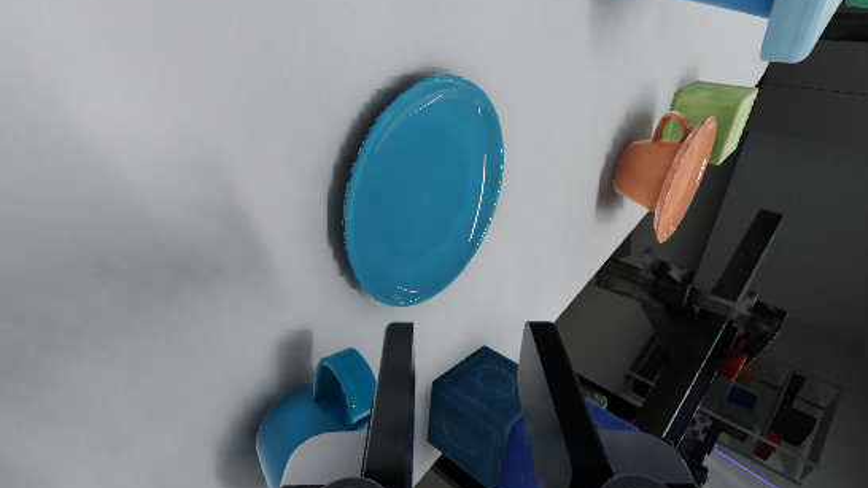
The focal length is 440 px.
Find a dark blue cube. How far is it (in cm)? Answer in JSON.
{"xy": [465, 426], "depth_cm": 26.1}
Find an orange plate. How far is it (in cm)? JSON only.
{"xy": [695, 158], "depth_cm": 36.0}
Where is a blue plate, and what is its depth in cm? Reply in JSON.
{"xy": [406, 175], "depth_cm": 17.6}
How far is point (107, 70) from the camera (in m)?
0.10
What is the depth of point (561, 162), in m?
0.28
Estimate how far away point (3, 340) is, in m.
0.10
